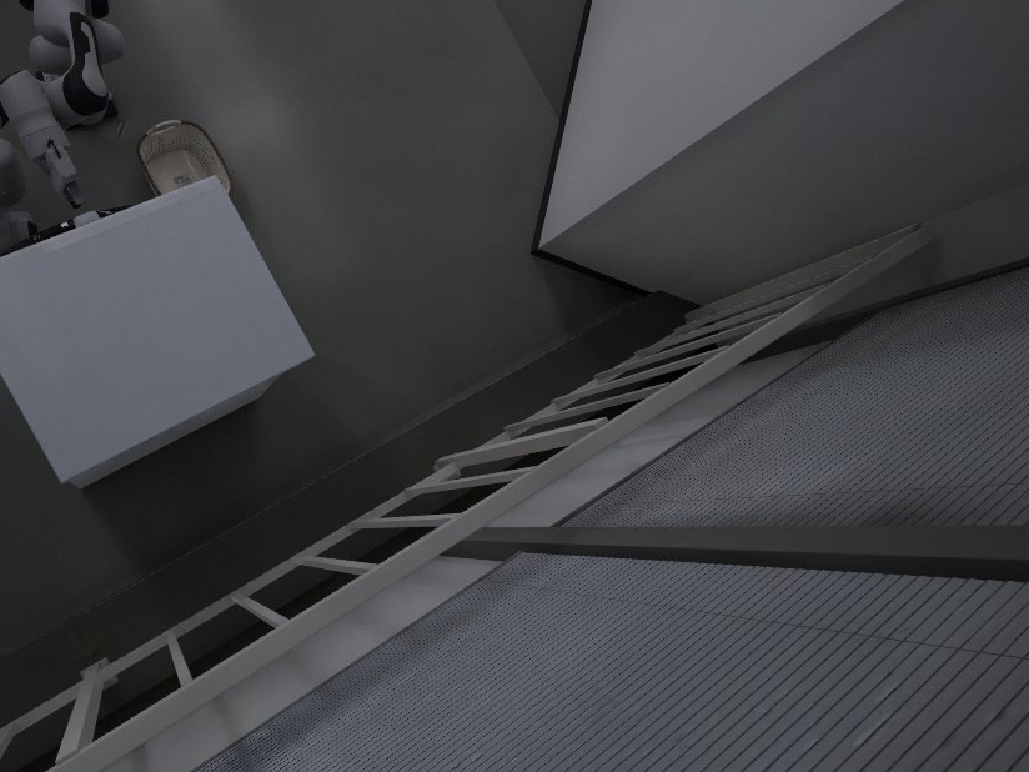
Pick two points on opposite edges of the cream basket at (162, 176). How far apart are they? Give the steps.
Real span ≈ 25.4 cm
Opposite edges: (138, 158), (222, 158)
Span in pixels = 222 - 138 = 84 px
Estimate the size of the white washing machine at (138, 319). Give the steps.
Real span ≈ 59.9 cm
Opposite edges: (7, 387), (262, 256)
Span in pixels = √((262 - 7)² + (387 - 256)²) = 287 px
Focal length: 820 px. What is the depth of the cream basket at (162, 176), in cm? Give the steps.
Distance = focal length · real span / span in pixels = 820 · 25.4 / 84 = 248.0 cm
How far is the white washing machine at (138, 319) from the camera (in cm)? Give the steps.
Distance = focal length · real span / span in pixels = 820 · 59.9 / 287 = 171.1 cm
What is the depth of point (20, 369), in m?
1.69
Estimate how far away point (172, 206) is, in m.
1.86
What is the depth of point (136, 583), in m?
2.40
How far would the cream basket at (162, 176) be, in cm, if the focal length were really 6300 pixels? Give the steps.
Distance = focal length · real span / span in pixels = 6300 · 25.4 / 84 = 1905.0 cm
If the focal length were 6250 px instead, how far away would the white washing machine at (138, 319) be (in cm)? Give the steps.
Distance = focal length · real span / span in pixels = 6250 · 59.9 / 287 = 1304.4 cm
